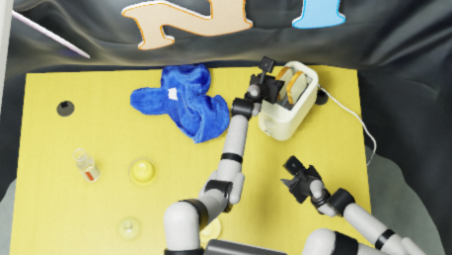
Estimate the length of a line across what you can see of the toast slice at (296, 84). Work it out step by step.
Actual size ≈ 9.7 cm
Edge pixels: (288, 98), (304, 74)
Size in pixels = √((304 - 288)² + (98 - 74)²) = 29 px
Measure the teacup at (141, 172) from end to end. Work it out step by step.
Actual size ≈ 9.0 cm
Edge pixels: (130, 172), (157, 172)
Size in pixels = 157 - 130 = 27 px
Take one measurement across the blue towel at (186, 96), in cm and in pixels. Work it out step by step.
Actual size ≈ 21.6 cm
Edge pixels: (173, 120), (204, 66)
Size in pixels = √((204 - 173)² + (120 - 66)²) = 62 px
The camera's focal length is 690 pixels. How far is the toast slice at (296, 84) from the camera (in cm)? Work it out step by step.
Distance = focal length × actual size / size in pixels = 690 × 9.7 / 29 = 230.8 cm
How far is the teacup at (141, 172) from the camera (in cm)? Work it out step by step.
Distance = focal length × actual size / size in pixels = 690 × 9.0 / 27 = 230.0 cm
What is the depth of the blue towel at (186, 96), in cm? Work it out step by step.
Distance = focal length × actual size / size in pixels = 690 × 21.6 / 62 = 240.4 cm
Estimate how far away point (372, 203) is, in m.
3.07
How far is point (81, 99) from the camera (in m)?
2.39
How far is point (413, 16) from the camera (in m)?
2.14
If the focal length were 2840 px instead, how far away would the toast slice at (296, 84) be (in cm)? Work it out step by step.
Distance = focal length × actual size / size in pixels = 2840 × 9.7 / 29 = 949.9 cm
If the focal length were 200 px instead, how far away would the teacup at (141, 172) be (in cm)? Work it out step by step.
Distance = focal length × actual size / size in pixels = 200 × 9.0 / 27 = 66.7 cm
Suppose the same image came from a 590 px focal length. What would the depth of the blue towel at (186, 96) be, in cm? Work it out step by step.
Distance = focal length × actual size / size in pixels = 590 × 21.6 / 62 = 205.5 cm
